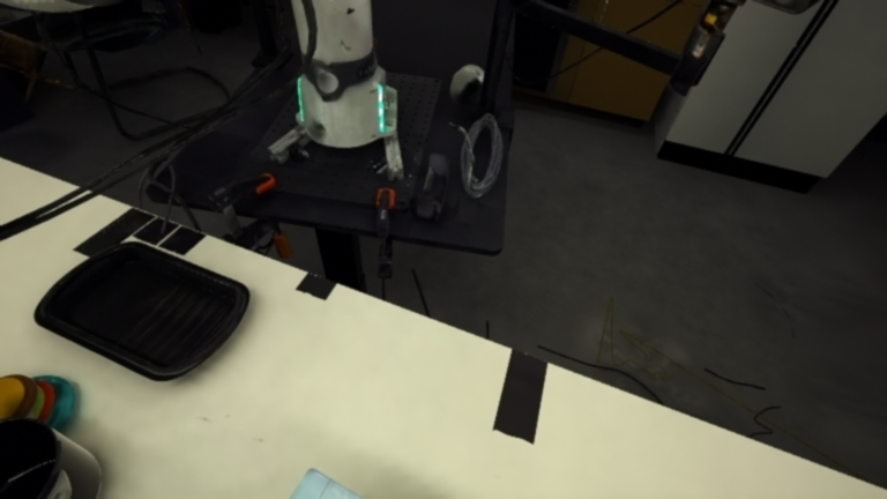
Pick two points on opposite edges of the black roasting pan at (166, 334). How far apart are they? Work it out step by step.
True size ≈ 16.6 cm
Edge pixels: (115, 362), (168, 252)
Size in pixels = √((168 − 115)² + (362 − 252)²) = 122 px
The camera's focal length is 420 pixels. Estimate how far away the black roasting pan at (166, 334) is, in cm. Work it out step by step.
Distance = focal length × true size / size in pixels = 420 × 16.6 / 122 = 57.1 cm
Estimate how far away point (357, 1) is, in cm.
58.6
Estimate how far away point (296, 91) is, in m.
0.909
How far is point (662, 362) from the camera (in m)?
1.458
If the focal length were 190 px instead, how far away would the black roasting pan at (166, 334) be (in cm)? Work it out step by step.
Distance = focal length × true size / size in pixels = 190 × 16.6 / 122 = 25.9 cm
